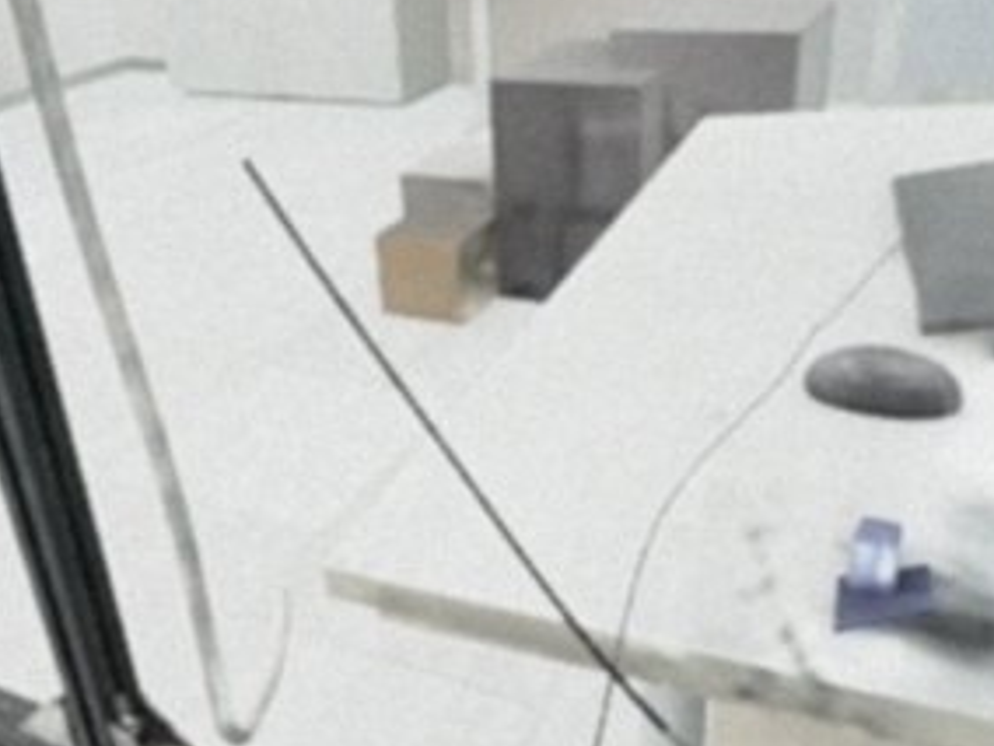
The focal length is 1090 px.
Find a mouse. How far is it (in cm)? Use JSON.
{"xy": [845, 376], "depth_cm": 71.2}
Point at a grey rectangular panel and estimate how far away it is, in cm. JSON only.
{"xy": [974, 225], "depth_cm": 95.3}
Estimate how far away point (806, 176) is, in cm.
115.0
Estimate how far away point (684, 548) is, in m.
0.60
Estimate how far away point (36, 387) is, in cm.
34.8
